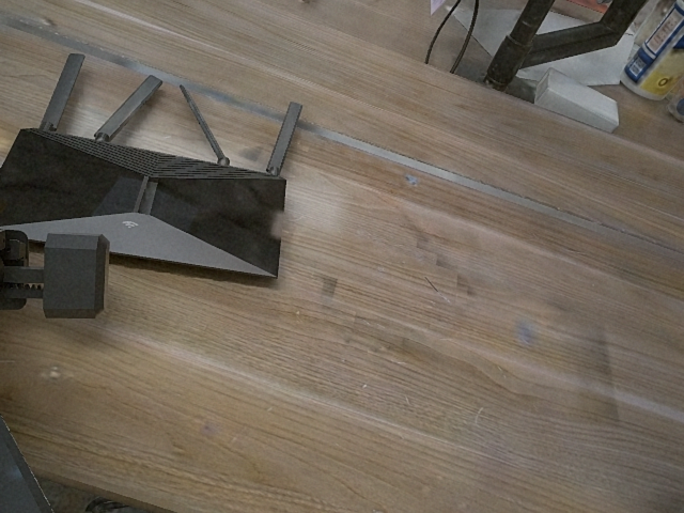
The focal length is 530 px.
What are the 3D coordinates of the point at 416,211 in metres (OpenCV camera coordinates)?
(0.089, -0.055, 0.639)

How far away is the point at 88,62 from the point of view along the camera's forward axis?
2.125 feet

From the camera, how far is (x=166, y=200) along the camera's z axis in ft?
1.64

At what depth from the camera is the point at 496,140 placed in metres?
0.78

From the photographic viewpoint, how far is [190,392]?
430 millimetres

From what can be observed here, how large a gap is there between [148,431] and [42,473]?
0.243 ft

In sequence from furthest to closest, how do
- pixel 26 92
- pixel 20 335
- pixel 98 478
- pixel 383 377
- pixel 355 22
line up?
1. pixel 355 22
2. pixel 26 92
3. pixel 383 377
4. pixel 20 335
5. pixel 98 478

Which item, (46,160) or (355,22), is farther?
(355,22)

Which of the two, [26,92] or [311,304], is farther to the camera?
[26,92]

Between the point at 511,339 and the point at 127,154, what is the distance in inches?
17.08

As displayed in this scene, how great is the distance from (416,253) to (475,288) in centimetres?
7.5

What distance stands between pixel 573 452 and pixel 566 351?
11.3 cm

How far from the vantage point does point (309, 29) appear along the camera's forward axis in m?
0.84

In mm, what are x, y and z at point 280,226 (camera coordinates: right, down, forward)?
(-61, -30, 530)

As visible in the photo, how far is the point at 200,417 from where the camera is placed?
42.0cm

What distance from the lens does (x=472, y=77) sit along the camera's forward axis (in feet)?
3.10

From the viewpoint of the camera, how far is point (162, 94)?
0.65 metres

